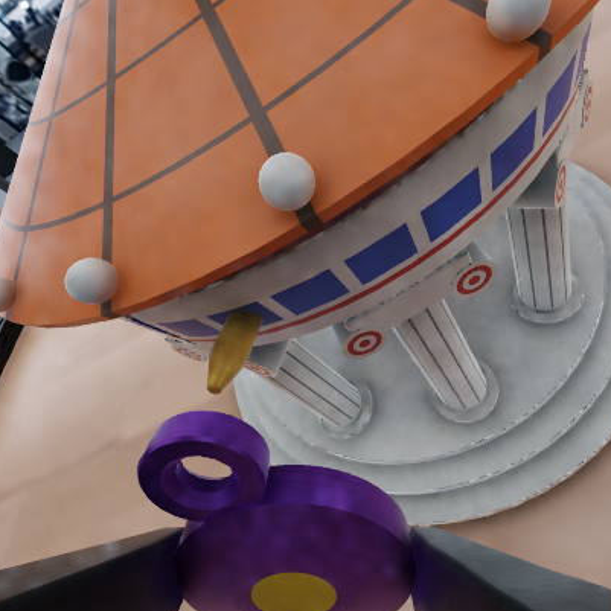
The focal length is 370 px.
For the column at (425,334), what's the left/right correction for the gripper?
Just about 3.1 cm to the right.

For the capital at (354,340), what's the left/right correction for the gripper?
Just about 1.1 cm to the right.

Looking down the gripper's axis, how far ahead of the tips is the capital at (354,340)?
2.3 cm from the fingertips.

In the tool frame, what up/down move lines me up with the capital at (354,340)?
It's 3.3 cm up in the gripper's frame.

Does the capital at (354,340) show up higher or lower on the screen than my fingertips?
In the frame, the capital at (354,340) appears higher than the fingertips.

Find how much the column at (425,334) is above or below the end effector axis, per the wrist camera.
Go 3.4 cm up.

